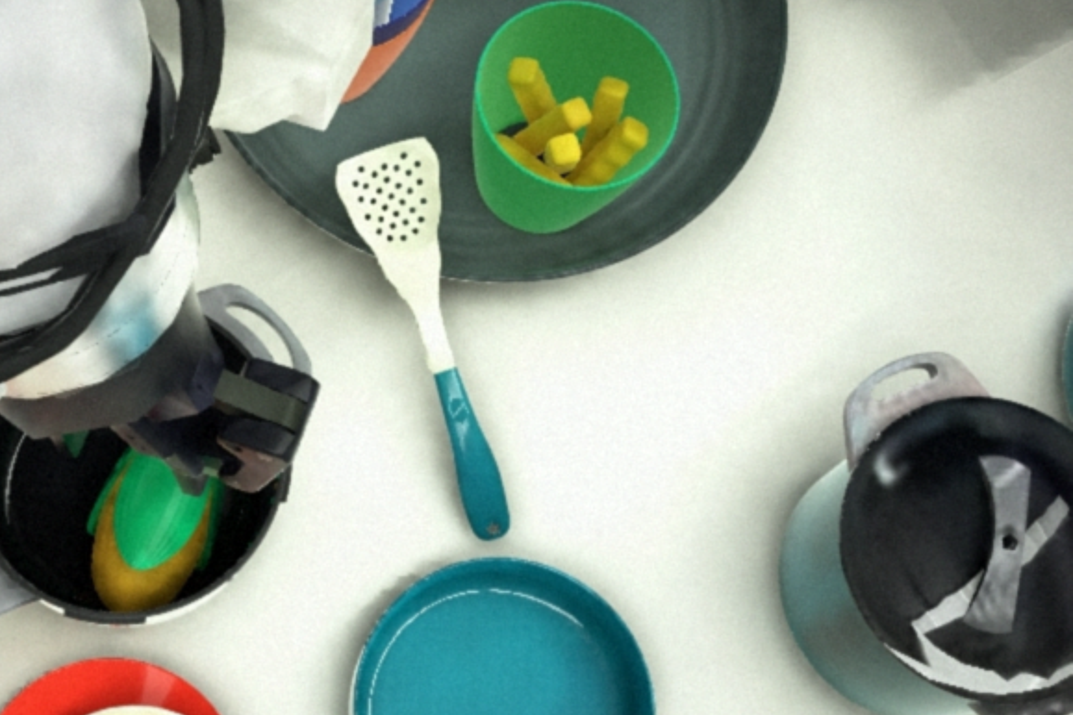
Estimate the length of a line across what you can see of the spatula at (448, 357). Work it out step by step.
Real size ≈ 15.7 cm
Edges: (378, 148), (507, 533)
Apparent size = √((507 - 378)² + (533 - 148)²) = 406 px
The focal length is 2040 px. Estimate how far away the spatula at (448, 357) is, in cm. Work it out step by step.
Depth = focal length · real size / apparent size = 2040 · 15.7 / 406 = 78.9 cm
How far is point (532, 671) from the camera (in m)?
0.78
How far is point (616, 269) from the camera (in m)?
0.84
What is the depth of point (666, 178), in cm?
84.0
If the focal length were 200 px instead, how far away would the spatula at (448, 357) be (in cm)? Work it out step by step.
Depth = focal length · real size / apparent size = 200 · 15.7 / 406 = 7.7 cm
